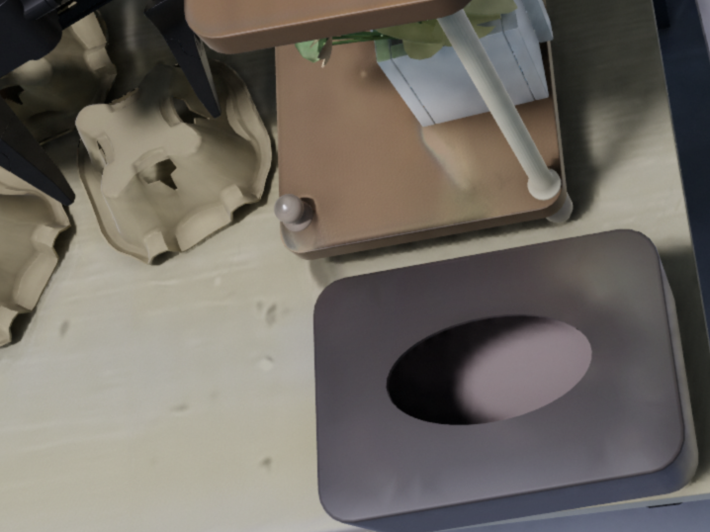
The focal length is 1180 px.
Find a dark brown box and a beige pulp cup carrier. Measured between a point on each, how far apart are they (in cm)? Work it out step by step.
Dark brown box: pixel (403, 382), depth ≈ 58.6 cm
Beige pulp cup carrier: pixel (133, 213), depth ≈ 62.5 cm
Difference in the image plane ≈ 16.7 cm
Depth difference = 62.5 - 58.6 = 3.9 cm
Distance = √(difference in the image plane² + depth difference²) = √(16.7² + 3.9²) = 17.1 cm
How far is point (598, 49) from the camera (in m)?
0.629
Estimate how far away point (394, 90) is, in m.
0.604
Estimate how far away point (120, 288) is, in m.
0.648
